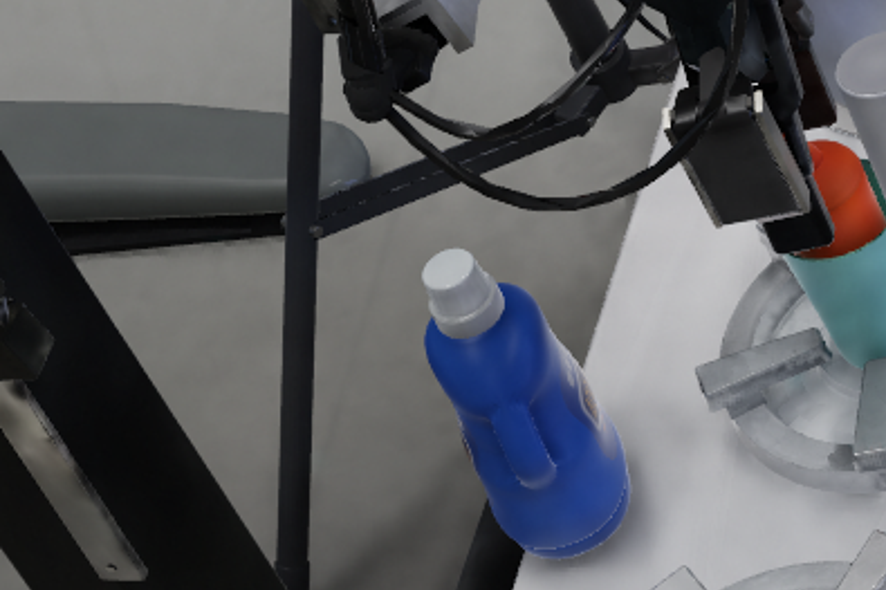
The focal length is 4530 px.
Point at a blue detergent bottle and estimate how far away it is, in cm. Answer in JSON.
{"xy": [550, 447], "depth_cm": 158.9}
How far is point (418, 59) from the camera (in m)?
1.424
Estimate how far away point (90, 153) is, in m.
2.497
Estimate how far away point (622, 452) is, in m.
1.634
